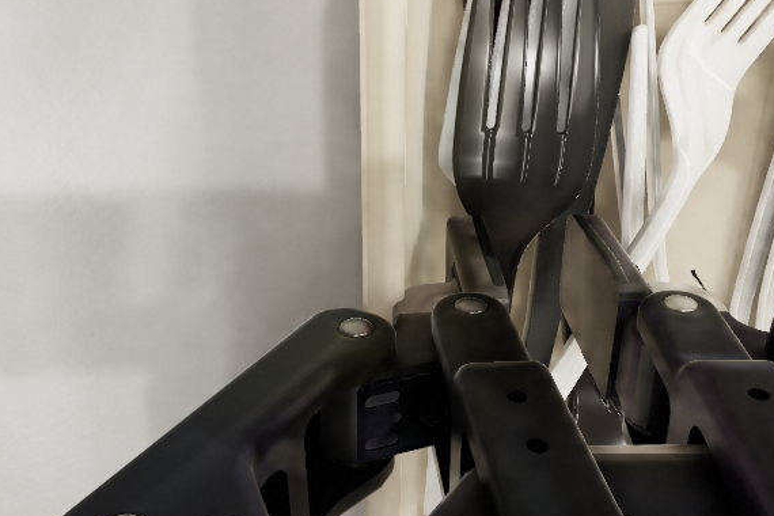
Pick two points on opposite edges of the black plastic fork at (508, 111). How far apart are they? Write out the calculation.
Physical span: about 2.7 cm
Edge pixels: (456, 106), (597, 120)
Apparent span = sqrt((597 - 456)^2 + (120 - 106)^2) = 142 px
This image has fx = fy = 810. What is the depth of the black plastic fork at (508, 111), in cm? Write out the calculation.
Distance = focal length * physical span / apparent span = 810 * 2.7 / 142 = 15.4 cm
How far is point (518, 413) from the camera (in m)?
0.094
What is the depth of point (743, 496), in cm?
8.6
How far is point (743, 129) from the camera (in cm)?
20.0
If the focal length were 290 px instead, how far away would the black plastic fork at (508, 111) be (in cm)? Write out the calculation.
Distance = focal length * physical span / apparent span = 290 * 2.7 / 142 = 5.5 cm
